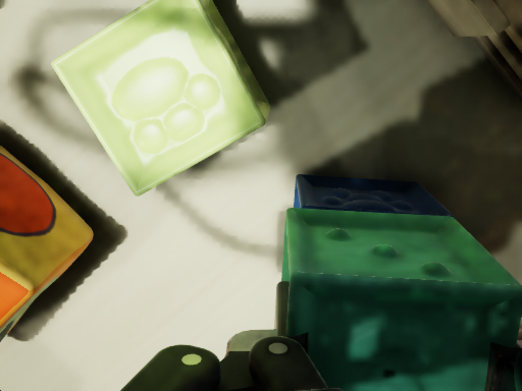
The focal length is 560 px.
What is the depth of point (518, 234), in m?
0.248
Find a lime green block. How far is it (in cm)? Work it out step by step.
Pixel: (137, 67)
Opposite edges: (122, 16), (203, 159)
Apparent size = sqrt((203 - 122)^2 + (159 - 16)^2) = 164 px
Real size ≈ 5.3 cm
Distance = focal length * real size / apparent size = 560 * 5.3 / 164 = 18.1 cm
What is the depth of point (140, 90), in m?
0.189
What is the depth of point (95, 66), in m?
0.188
